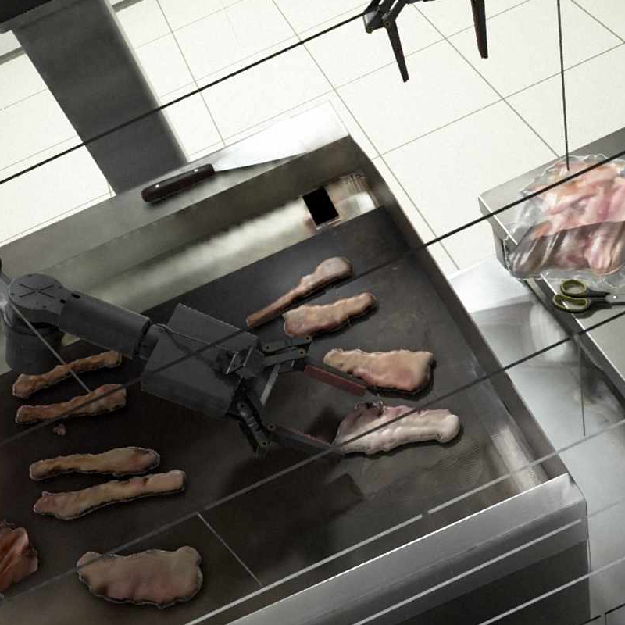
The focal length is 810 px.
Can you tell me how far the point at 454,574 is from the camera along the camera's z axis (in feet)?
2.304

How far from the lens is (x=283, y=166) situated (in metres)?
1.126

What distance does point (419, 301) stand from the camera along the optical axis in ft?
3.165

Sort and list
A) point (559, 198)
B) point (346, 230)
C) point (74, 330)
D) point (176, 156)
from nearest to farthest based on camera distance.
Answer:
point (74, 330)
point (346, 230)
point (559, 198)
point (176, 156)

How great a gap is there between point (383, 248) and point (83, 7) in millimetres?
580

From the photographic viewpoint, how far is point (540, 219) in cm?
127.4

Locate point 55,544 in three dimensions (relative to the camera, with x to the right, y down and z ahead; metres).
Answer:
(-0.283, 0.256, 0.894)

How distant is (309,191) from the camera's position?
116.0 centimetres

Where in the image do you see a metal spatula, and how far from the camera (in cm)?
[276,138], 115.8 cm

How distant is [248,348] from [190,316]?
84 mm

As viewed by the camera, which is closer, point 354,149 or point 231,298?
point 231,298

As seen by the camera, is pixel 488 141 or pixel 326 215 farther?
pixel 488 141

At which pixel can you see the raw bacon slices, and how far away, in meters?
(612, 213), 1.220 meters

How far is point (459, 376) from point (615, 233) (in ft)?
1.526

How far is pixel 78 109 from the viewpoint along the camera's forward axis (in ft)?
4.275

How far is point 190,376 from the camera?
0.831 meters

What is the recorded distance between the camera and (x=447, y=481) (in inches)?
31.86

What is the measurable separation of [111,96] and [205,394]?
0.675 metres

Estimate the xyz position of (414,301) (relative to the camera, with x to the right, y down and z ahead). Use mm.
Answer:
(122, -13, 968)
